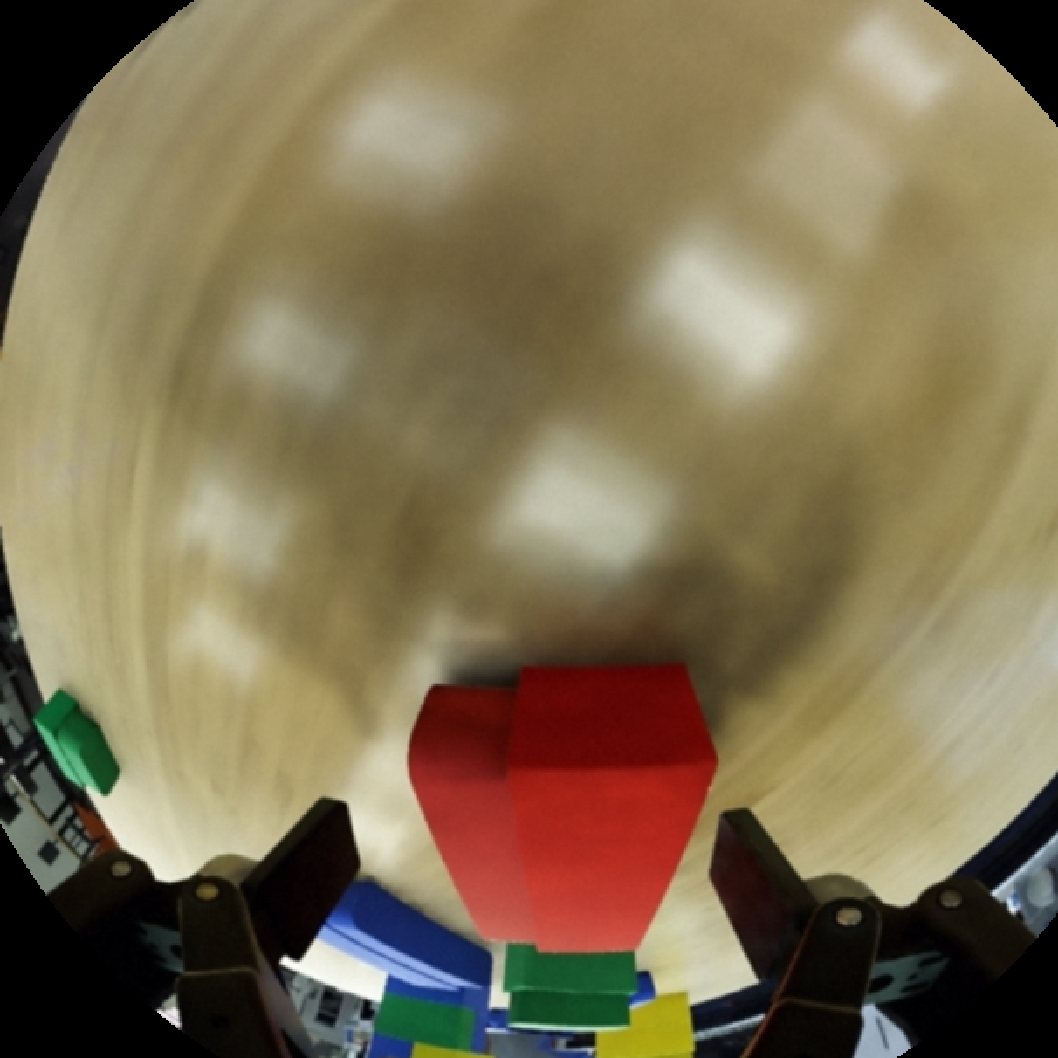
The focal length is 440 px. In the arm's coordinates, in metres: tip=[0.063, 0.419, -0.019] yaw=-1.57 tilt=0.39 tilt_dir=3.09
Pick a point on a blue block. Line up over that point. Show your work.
Blue block: pixel (425, 943)
Going straight down, the gripper lands at: (538, 774)
Offset right in the picture ≈ -0.061 m
Offset up in the picture ≈ -0.148 m
Picture right, in the arm's axes = (cos(yaw), sin(yaw)) = (cos(-1.57), sin(-1.57)) = (0.001, -1.000)
Picture up, in the arm's axes = (-sin(yaw), cos(yaw)) = (1.000, 0.001)
Move = offset right × picture right + offset up × picture up = -0.061 × (0.001, -1.000) + (-0.148) × (1.000, 0.001) = (-0.148, 0.061) m
New position = tip + move = (0.063, 0.419) + (-0.148, 0.061) = (-0.085, 0.480) m
Distance to move = √((-0.148)² + 0.061²) = 0.160 m
Already lined up (within 0.02 m)? 0.160 ≥ 0.02, so no
